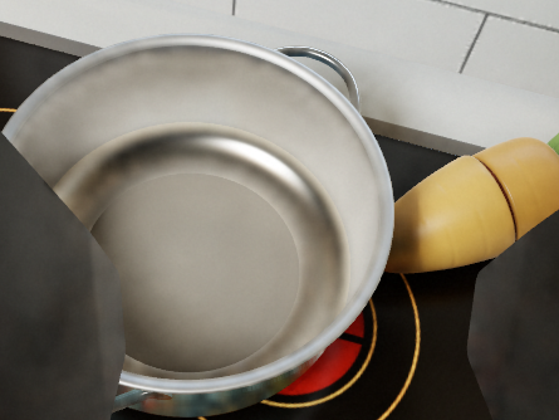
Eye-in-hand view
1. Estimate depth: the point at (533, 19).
about 31.1 cm
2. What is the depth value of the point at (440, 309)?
about 28.8 cm
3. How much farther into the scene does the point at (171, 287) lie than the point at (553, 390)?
about 20.7 cm
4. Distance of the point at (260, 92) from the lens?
about 28.4 cm
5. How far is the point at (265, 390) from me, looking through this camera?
about 24.4 cm
